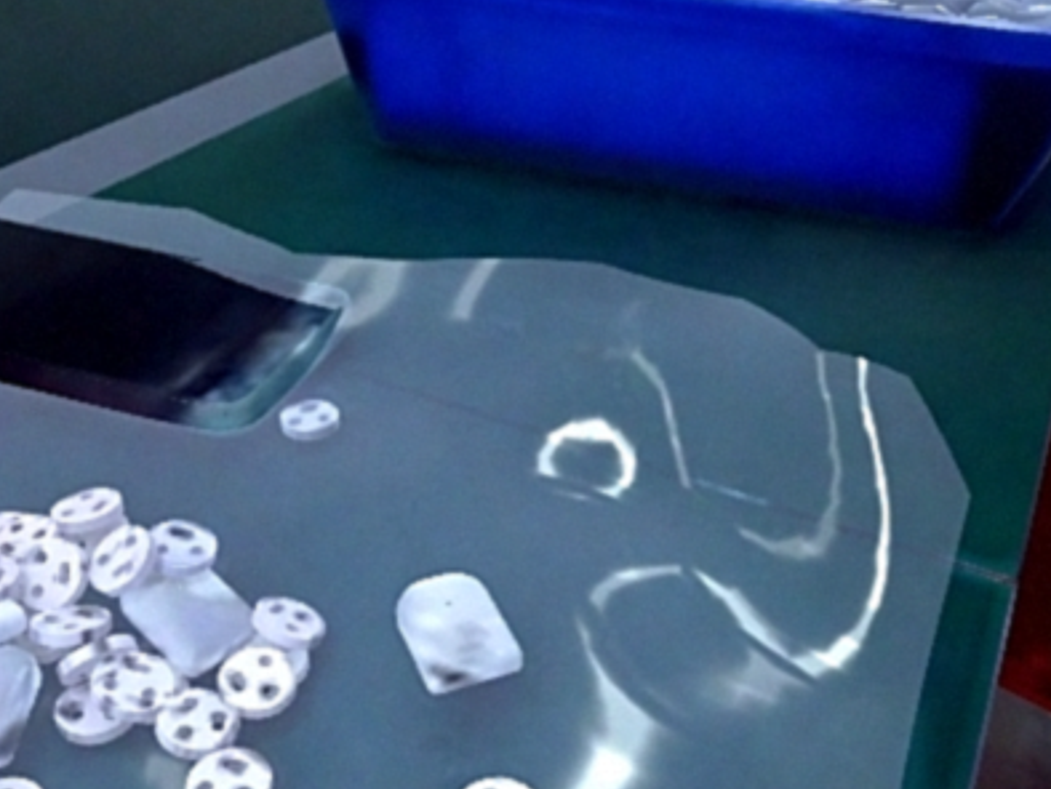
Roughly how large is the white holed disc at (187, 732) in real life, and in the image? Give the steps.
Physical span ≈ 1.6 cm
Edges: (169, 751), (220, 700)
Span in the image = √((220 - 169)² + (751 - 700)²) = 72 px
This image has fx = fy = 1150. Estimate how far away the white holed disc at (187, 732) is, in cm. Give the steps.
Distance = focal length × physical span / span in the image = 1150 × 1.6 / 72 = 25.6 cm
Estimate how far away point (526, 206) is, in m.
0.507
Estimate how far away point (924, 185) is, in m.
0.487
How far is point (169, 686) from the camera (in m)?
0.257
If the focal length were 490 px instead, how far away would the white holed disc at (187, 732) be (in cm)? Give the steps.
Distance = focal length × physical span / span in the image = 490 × 1.6 / 72 = 10.9 cm
